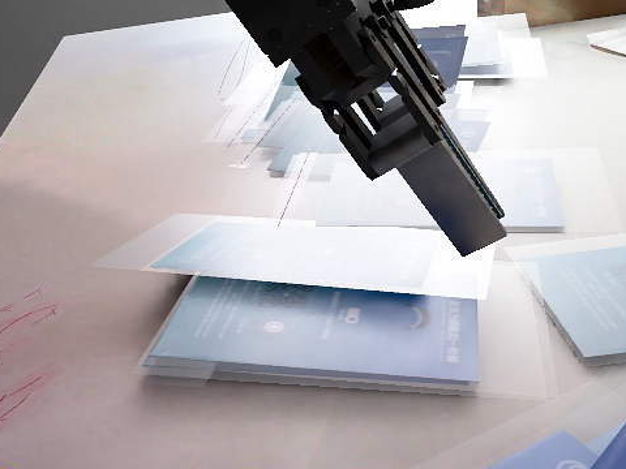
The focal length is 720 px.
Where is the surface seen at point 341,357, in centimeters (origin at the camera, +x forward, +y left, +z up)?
(29.1, -1.1, -5.0)

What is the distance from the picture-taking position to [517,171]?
1.447ft

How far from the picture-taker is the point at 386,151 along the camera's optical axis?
0.30m

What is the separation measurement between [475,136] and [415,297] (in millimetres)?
192

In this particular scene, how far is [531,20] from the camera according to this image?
801mm

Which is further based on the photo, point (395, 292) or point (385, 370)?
point (395, 292)

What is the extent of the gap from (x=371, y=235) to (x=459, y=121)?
0.15 m

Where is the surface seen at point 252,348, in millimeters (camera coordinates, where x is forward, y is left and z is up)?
(300, 25, -48)

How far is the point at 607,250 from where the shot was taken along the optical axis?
356 millimetres

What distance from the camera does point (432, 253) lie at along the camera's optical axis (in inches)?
14.28

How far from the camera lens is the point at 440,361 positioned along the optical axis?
0.29 meters

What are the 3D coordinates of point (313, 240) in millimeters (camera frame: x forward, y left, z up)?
(388, 0, -3)

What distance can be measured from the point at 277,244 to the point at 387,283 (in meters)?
0.08

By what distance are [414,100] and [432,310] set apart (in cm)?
9.3

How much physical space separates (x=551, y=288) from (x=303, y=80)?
148 mm

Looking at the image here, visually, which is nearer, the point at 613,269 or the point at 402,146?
the point at 402,146

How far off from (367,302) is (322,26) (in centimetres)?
12.4

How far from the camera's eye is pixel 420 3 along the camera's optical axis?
0.30 meters

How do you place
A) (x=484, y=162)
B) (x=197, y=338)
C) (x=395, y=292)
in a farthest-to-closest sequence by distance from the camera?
(x=484, y=162) > (x=395, y=292) > (x=197, y=338)

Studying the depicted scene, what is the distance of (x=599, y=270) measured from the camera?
1.118 ft

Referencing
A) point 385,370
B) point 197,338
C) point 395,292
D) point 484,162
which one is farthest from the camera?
point 484,162

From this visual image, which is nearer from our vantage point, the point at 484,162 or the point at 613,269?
the point at 613,269

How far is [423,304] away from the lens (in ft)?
1.06
